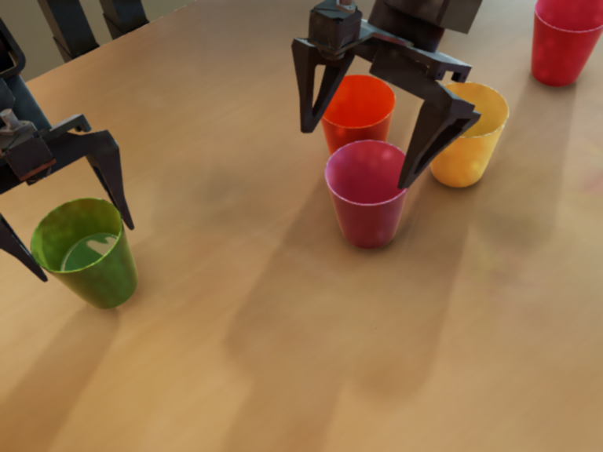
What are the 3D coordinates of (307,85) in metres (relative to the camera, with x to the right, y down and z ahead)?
(0.005, -0.113, 0.505)

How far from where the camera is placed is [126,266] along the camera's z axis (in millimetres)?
537

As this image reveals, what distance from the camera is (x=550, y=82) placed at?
2.299ft

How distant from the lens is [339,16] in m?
0.388

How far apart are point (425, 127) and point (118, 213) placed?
260 millimetres

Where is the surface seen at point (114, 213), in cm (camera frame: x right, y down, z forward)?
(-16.0, -1.1, 53.5)

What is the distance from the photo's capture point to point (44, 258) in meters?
0.525

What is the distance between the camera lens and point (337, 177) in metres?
0.578

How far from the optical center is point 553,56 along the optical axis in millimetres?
669

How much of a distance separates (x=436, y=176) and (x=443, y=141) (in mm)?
158

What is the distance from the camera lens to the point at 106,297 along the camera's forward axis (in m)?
0.542

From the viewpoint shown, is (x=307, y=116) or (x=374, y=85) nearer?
(x=307, y=116)

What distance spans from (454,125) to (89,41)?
0.746 meters

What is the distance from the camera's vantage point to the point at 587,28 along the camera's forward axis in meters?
0.690

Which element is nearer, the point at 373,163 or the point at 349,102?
the point at 373,163

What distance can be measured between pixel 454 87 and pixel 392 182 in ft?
0.374
